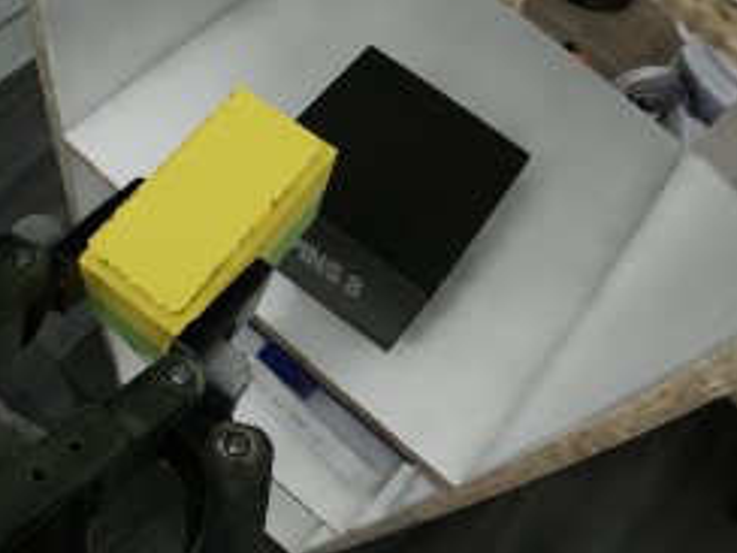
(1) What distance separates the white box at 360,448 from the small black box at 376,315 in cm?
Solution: 26.3
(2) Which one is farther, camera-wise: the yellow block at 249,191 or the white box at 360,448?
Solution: white box
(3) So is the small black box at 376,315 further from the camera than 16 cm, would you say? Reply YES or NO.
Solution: YES
